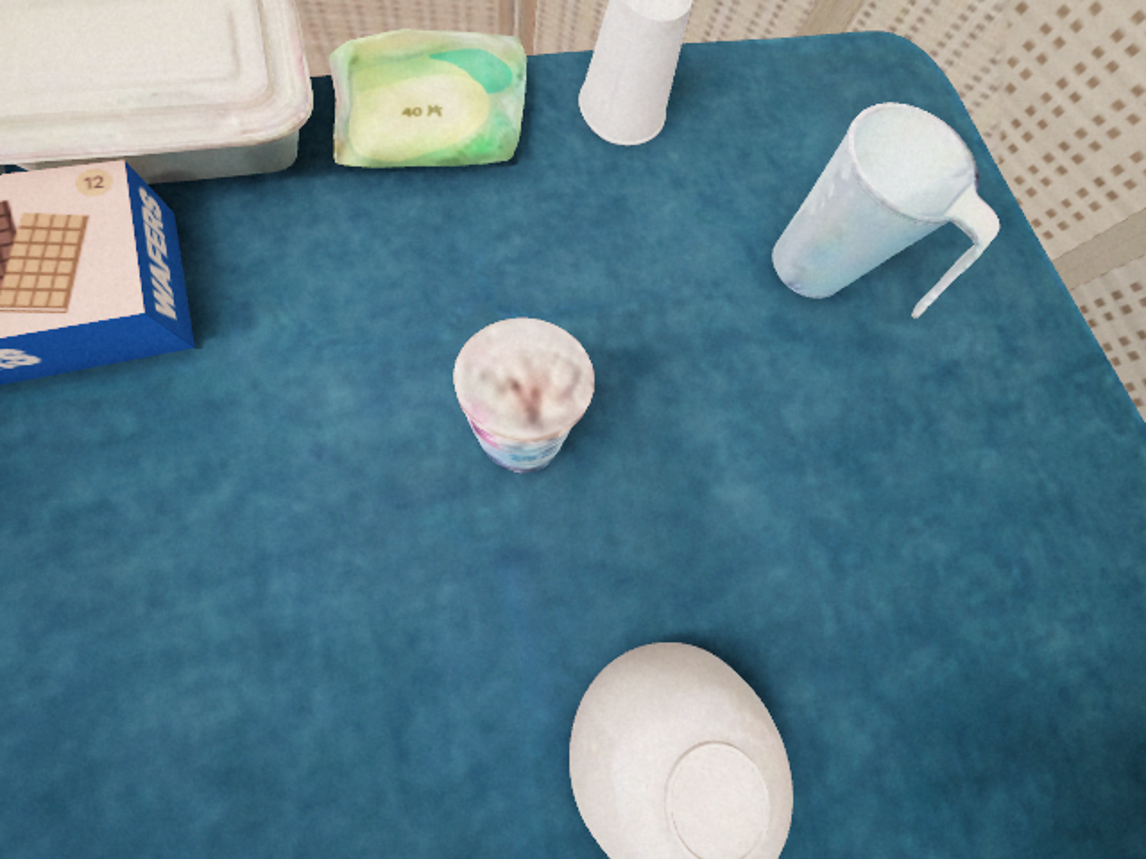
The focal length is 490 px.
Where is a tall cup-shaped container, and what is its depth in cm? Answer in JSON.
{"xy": [874, 204], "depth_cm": 27.3}
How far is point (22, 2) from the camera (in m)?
0.274
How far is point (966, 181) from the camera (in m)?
0.287
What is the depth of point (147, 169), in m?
0.298
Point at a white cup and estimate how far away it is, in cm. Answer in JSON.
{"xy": [632, 77], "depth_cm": 33.6}
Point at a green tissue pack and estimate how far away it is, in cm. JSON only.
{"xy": [421, 76], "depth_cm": 32.7}
